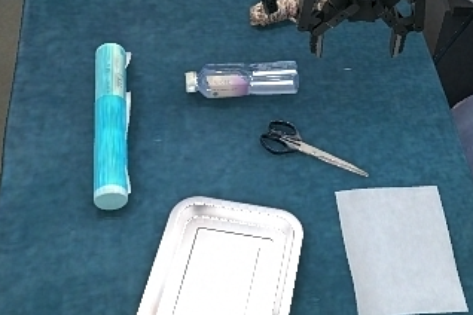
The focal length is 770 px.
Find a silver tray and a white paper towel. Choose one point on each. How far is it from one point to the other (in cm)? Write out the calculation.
Silver tray: pixel (252, 263), depth ≈ 107.1 cm
White paper towel: pixel (394, 256), depth ≈ 110.4 cm
Gap across the image ≈ 20.1 cm
Depth gap = 110.4 − 107.1 = 3.3 cm
Distance = √(gap across the image² + depth gap²) = √(20.1² + 3.3²) = 20.4 cm
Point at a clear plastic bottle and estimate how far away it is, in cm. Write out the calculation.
Position in the image: (274, 76)
Edges: (196, 81), (298, 77)
Size in pixels = √((298 − 196)² + (81 − 77)²) = 102 px
Actual size ≈ 16.5 cm
Depth = focal length × actual size ÷ size in pixels = 770 × 16.5 ÷ 102 = 124.6 cm
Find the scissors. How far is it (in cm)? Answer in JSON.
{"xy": [290, 146], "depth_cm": 121.0}
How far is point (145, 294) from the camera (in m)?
1.00
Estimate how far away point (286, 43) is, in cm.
137.8
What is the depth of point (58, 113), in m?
1.21
